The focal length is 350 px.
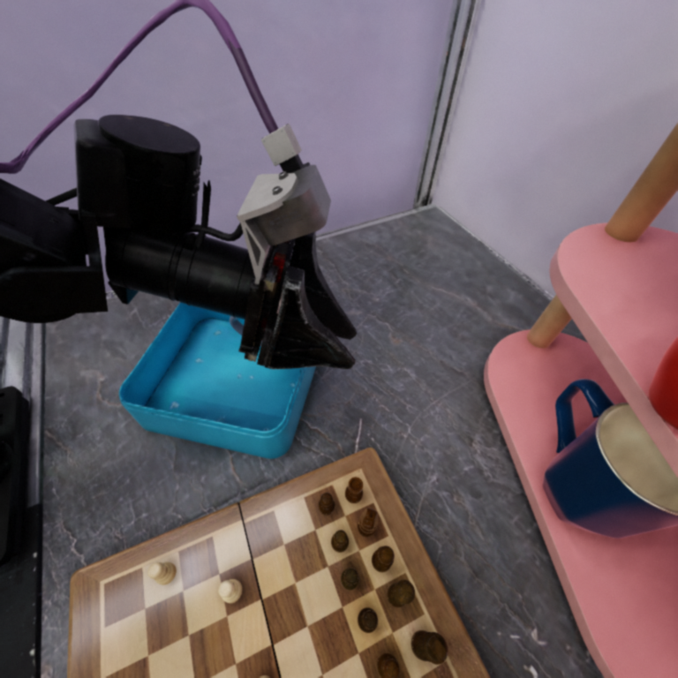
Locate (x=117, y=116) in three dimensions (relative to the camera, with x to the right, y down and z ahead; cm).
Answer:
(-14.0, -14.1, 22.4)

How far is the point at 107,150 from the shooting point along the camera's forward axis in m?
0.201

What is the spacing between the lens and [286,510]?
1.093ft

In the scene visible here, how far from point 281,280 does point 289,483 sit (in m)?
0.205

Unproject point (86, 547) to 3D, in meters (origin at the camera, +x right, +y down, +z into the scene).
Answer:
(-0.238, 0.197, 0.334)

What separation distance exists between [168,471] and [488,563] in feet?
1.098

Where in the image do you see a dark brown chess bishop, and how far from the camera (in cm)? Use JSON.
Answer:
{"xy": [381, 563], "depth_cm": 28.6}

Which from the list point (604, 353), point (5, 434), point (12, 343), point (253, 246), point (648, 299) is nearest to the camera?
point (253, 246)

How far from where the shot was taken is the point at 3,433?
14.90 inches

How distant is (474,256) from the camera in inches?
24.60

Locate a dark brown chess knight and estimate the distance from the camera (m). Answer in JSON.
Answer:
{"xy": [366, 525], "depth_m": 0.296}

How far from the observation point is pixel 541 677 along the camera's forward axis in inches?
11.22

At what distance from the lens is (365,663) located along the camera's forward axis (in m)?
0.268

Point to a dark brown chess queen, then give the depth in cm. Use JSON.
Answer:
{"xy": [406, 594], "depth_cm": 25.6}

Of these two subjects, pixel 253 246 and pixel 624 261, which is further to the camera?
pixel 624 261

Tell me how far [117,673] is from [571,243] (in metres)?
0.510

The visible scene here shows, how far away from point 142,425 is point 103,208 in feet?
0.854

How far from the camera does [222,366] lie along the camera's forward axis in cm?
46.2

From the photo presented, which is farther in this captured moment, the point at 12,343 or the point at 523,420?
the point at 12,343

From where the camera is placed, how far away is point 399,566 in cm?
30.8
